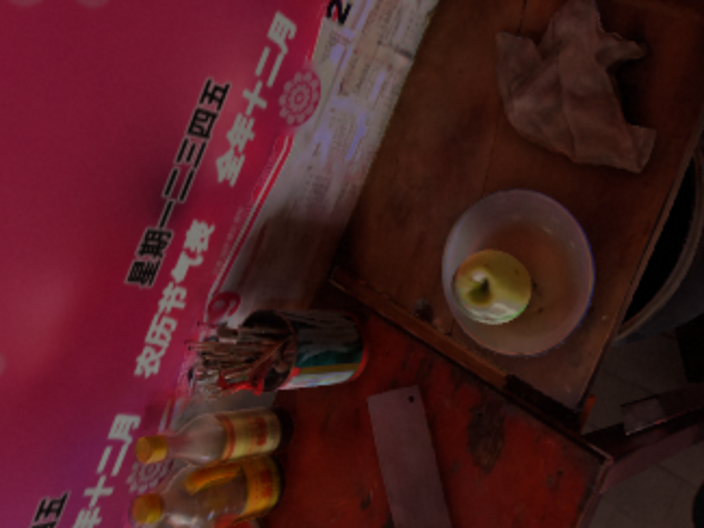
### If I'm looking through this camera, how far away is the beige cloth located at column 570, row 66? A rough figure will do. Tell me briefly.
93 centimeters.

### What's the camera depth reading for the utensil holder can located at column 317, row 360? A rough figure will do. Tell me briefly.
About 102 centimeters.

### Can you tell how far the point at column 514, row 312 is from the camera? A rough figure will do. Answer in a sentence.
I'd estimate 95 centimeters.

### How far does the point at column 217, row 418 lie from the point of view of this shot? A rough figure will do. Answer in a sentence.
The camera is 107 centimeters from the point at column 217, row 418.

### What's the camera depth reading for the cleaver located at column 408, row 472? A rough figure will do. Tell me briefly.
Estimated at 106 centimeters.

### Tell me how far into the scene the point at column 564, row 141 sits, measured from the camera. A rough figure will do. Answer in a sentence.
It's 94 centimeters away.

